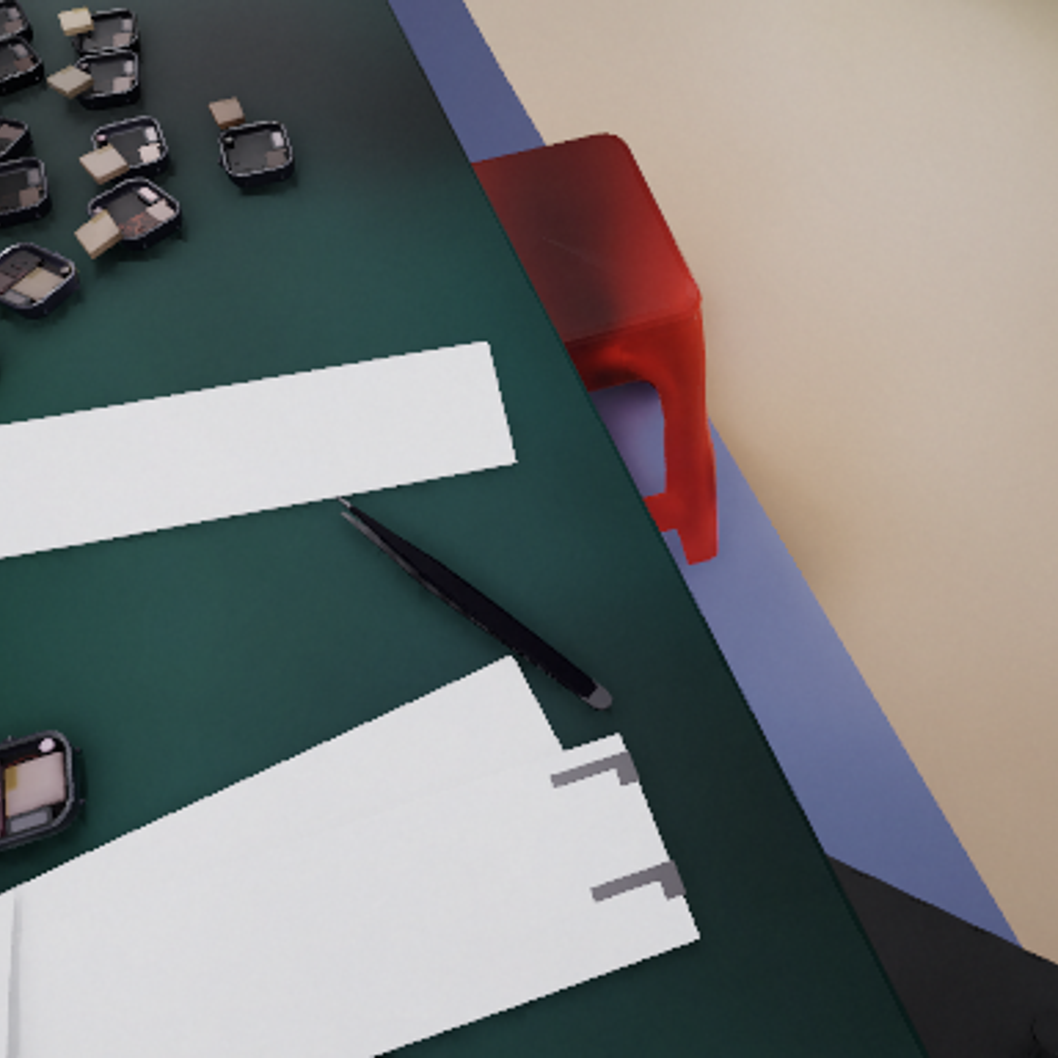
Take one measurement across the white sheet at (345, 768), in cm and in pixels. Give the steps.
Real size ≈ 17.1 cm
Endpoints: (66, 862), (537, 704)
Apparent size = sqrt((537 - 66)^2 + (862 - 704)^2) = 497 px
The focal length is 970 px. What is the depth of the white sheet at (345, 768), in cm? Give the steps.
Distance = focal length * real size / apparent size = 970 * 17.1 / 497 = 33.4 cm
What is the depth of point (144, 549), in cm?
40.4
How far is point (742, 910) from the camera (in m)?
0.32
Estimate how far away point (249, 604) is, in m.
0.39
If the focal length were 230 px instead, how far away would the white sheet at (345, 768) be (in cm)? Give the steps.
Distance = focal length * real size / apparent size = 230 * 17.1 / 497 = 7.9 cm
